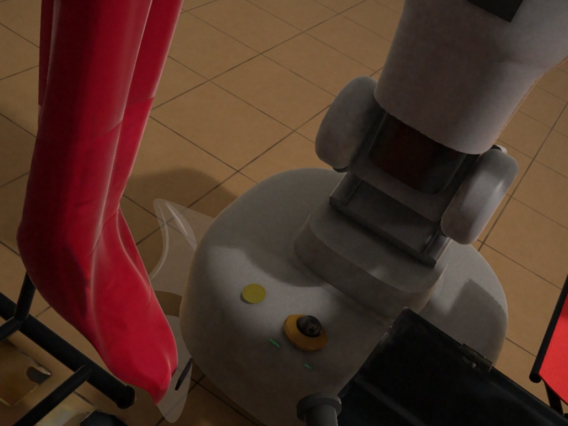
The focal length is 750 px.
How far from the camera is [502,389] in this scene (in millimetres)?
829

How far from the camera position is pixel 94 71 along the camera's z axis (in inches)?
23.94

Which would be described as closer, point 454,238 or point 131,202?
point 454,238

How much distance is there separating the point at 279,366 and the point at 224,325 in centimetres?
11.1

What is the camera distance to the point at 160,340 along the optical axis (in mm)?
950

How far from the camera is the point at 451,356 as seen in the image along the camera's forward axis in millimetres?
845

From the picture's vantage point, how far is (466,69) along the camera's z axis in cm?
89.2

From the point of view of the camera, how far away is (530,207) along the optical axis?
2.192 m

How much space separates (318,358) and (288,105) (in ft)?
3.949

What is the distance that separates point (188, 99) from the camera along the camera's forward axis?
206.9cm

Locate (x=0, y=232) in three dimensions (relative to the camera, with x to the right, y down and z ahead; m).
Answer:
(-0.561, 0.038, 1.477)

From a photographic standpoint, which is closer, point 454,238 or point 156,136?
point 454,238

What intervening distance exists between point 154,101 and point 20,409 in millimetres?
1020

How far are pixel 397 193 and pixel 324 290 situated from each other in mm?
226

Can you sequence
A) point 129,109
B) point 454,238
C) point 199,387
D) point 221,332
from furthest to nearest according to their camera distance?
point 199,387 → point 221,332 → point 454,238 → point 129,109

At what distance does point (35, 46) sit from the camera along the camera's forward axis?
6.685 ft

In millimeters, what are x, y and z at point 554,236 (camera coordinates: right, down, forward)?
(767, 65, 2111)

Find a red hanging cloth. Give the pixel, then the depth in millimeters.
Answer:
(126, 54), 631 millimeters
